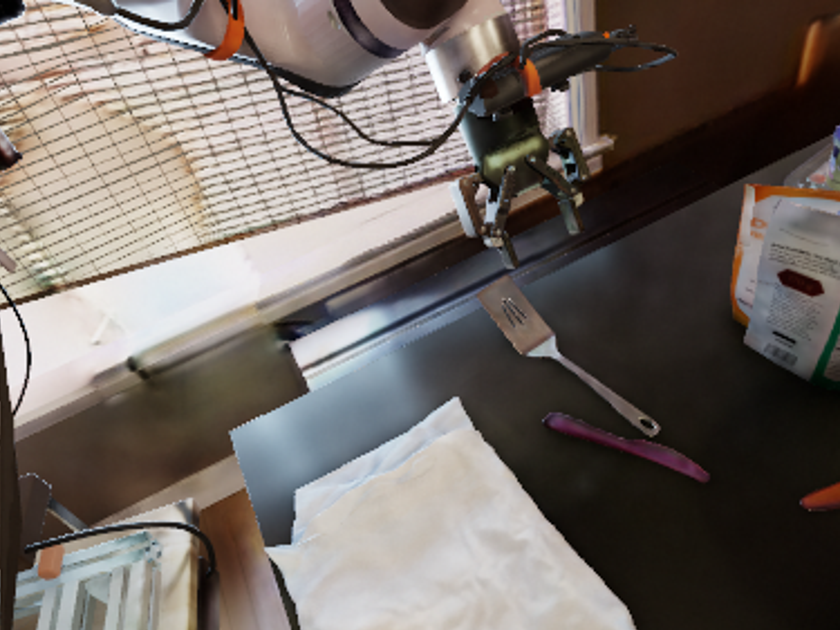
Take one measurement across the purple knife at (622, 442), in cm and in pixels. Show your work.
Actual span ~ 17.1 cm
Endpoints: (547, 416), (705, 472)
Span in pixels = sqrt((705 - 547)**2 + (472 - 416)**2) = 168 px
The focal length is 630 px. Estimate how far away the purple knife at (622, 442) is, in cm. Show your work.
Distance from the camera = focal length * actual span / span in pixels = 630 * 17.1 / 168 = 64.1 cm
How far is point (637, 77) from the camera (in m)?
1.45
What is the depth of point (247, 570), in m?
1.52
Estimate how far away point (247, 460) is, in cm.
77.0
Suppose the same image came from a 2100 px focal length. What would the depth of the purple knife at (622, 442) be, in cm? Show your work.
Distance from the camera = focal length * actual span / span in pixels = 2100 * 17.1 / 168 = 213.8 cm
